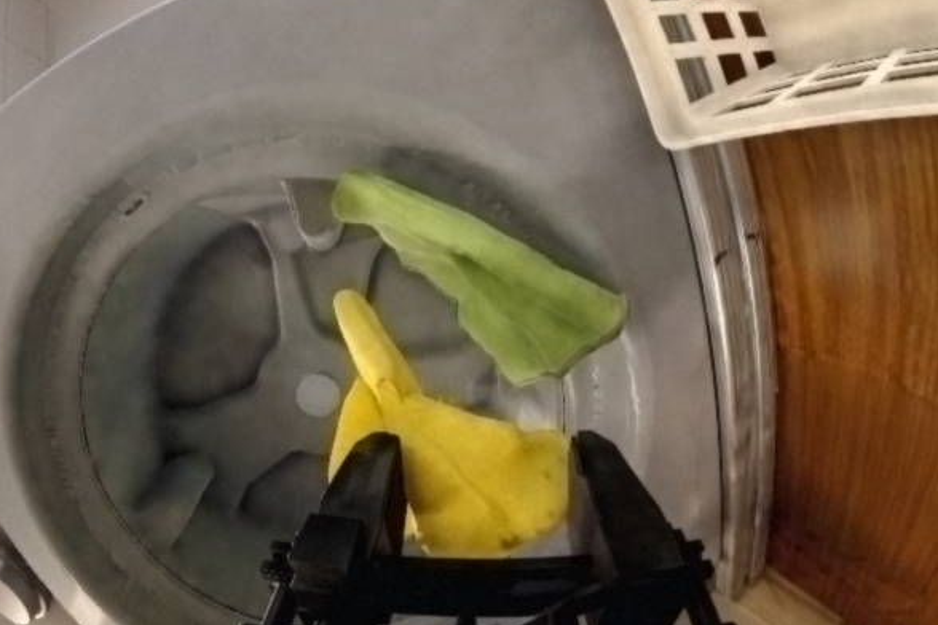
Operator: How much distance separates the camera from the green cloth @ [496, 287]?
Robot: 6.4 in
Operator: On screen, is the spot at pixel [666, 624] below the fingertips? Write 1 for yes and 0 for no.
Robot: 1
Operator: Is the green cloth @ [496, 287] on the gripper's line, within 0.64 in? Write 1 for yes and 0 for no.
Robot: 0
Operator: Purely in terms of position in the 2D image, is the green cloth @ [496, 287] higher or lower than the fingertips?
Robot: higher
